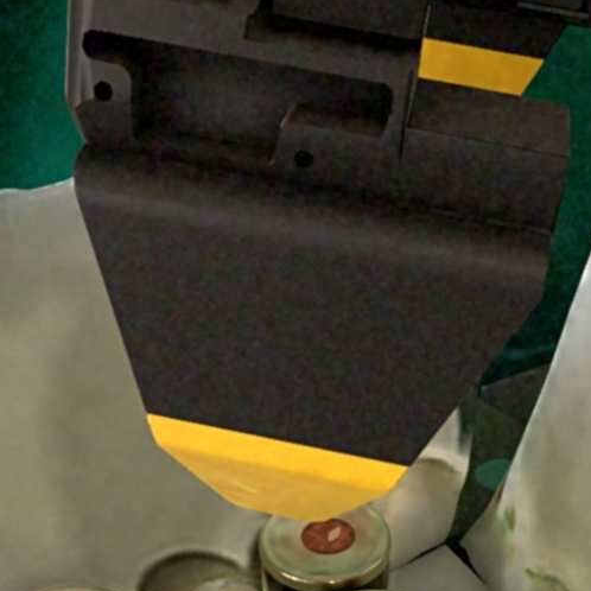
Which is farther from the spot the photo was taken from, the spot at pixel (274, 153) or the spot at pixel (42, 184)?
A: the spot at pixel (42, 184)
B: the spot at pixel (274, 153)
A
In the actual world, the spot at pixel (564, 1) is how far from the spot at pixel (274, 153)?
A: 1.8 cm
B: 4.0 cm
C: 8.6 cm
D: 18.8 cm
B
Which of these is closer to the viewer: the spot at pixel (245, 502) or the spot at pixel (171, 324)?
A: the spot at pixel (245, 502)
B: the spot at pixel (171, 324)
B
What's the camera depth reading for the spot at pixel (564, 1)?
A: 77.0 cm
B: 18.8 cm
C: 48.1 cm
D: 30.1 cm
B
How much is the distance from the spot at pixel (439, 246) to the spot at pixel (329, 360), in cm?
2.1 cm
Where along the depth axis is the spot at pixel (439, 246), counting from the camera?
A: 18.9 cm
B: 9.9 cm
A
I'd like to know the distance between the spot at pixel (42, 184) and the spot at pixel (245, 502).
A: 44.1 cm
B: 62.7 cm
A
